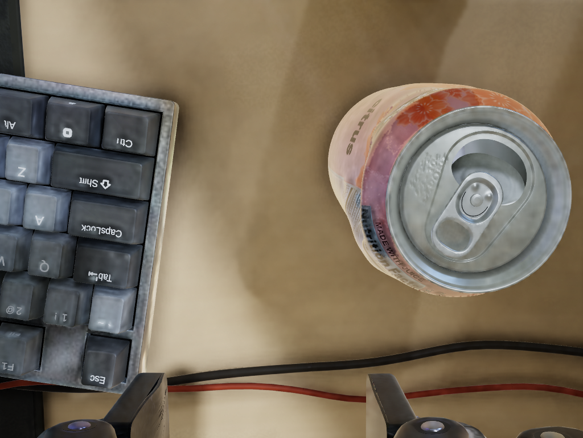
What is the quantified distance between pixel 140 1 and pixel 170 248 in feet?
0.367

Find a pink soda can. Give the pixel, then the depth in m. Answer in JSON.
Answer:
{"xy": [463, 206], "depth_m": 0.194}

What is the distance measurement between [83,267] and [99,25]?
107 millimetres

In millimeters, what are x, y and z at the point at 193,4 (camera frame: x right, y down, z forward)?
(-43, -94, 297)

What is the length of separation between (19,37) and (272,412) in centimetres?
21.0

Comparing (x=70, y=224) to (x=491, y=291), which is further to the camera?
(x=70, y=224)

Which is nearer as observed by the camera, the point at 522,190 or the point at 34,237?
the point at 522,190

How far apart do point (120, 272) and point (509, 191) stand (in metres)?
0.163

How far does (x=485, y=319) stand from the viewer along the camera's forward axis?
1.057ft

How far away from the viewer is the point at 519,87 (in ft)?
0.994

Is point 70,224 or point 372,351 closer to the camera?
point 70,224

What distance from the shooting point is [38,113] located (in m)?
0.280

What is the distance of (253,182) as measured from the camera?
31.1cm

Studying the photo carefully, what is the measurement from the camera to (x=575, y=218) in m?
0.313

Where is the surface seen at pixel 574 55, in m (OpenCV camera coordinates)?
(0.127, -0.073, 0.300)

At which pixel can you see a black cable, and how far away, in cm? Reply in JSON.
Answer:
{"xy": [405, 357], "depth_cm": 32.0}

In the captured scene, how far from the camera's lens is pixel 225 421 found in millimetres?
332

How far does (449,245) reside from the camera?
19.7cm

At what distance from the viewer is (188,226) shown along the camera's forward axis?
0.314m

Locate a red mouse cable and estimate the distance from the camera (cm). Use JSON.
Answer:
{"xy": [210, 386], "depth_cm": 31.9}
